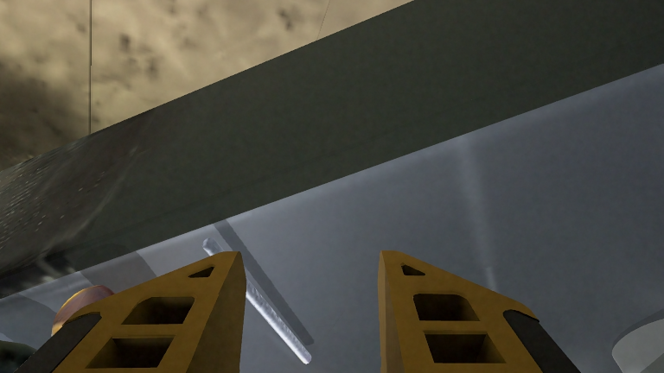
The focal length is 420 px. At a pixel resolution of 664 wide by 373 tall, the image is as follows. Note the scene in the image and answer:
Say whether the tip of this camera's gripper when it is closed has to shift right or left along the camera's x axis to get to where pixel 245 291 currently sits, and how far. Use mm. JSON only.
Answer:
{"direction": "left", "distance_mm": 17}

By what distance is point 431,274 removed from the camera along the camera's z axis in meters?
0.09

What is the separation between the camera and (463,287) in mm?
84

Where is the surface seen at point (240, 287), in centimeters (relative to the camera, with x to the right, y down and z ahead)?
(-2.3, 2.5, 10.3)

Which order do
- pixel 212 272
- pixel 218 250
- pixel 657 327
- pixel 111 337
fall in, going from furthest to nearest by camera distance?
pixel 657 327
pixel 218 250
pixel 212 272
pixel 111 337

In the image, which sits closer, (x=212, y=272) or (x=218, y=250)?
(x=212, y=272)

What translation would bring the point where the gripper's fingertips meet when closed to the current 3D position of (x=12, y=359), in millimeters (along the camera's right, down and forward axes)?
(-150, 65, 96)

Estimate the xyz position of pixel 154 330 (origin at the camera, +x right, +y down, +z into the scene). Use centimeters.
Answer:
(-3.0, 2.5, 7.1)

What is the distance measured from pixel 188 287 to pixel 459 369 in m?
0.05

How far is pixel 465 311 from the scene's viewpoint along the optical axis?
0.267 feet

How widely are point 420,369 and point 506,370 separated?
0.01 meters

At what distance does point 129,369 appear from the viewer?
0.205 feet

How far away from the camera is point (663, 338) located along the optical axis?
25.4cm

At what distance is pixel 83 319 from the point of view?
7.4cm

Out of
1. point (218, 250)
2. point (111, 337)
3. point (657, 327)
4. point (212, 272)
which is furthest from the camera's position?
point (657, 327)

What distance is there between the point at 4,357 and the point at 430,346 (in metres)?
0.22

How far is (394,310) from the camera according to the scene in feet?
0.25

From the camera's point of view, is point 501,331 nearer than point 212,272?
Yes

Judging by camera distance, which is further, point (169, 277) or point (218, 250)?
point (218, 250)

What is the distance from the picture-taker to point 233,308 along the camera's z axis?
0.313 feet

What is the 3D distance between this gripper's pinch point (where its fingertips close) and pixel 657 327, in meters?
0.27

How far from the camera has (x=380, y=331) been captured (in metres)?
0.10

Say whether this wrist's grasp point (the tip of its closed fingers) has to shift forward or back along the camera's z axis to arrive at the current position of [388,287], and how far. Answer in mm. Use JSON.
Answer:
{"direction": "back", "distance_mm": 20}

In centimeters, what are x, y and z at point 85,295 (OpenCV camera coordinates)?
(-11.3, 5.0, 19.0)

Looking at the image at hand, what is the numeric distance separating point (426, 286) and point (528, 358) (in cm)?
2.4

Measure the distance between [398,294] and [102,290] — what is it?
162 millimetres
